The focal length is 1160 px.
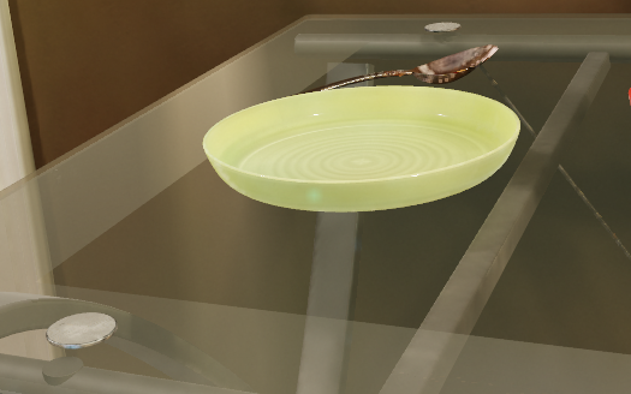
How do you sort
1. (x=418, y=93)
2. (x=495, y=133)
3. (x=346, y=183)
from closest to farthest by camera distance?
(x=346, y=183) < (x=495, y=133) < (x=418, y=93)

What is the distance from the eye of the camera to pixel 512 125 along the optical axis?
2.270 feet

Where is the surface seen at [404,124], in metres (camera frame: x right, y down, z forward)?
(0.058, -0.048, 0.763)

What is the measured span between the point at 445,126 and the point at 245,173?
17.2cm

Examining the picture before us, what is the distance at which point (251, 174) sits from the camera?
629 mm

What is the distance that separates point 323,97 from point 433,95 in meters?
0.073

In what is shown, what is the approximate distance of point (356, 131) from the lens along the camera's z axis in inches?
29.80

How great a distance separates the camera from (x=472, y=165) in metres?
0.624

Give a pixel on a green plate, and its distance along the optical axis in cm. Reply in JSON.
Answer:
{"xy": [350, 145], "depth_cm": 73.0}

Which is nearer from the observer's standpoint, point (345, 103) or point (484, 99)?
point (484, 99)

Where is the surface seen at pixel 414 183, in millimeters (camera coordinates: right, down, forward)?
(51, -7, 611)

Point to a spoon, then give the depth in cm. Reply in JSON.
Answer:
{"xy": [446, 73], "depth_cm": 87.2}

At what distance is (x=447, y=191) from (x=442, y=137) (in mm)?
111

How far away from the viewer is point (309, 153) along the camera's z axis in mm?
722

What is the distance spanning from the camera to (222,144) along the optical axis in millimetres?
719

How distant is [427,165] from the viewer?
0.685m

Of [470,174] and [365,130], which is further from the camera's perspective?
[365,130]

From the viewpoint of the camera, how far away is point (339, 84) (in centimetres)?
83.4
